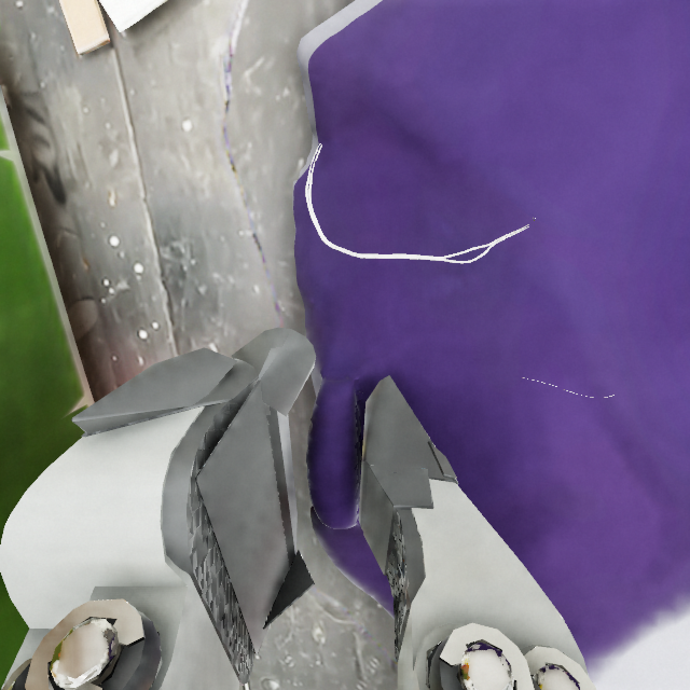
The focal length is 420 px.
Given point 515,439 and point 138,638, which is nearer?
point 138,638

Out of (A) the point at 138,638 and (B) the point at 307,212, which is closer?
(A) the point at 138,638

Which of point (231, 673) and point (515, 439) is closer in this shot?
point (231, 673)

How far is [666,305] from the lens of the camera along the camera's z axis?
0.084m

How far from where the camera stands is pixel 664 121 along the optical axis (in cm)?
7.8

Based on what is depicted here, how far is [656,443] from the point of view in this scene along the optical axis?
0.089 meters

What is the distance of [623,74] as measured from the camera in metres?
0.078

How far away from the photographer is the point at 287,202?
0.108m

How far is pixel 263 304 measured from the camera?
11.5 cm

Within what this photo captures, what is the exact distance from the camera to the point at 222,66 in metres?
0.106

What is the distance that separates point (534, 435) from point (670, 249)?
0.046 metres

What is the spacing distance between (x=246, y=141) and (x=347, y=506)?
9.2cm

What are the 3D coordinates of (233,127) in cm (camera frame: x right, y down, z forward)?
(-2.9, -5.6, 10.8)

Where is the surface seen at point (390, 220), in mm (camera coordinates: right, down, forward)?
(10, -28, 95)

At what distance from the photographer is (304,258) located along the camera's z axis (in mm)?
103

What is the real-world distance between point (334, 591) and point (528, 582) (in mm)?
87

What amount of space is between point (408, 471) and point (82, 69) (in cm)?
13.6

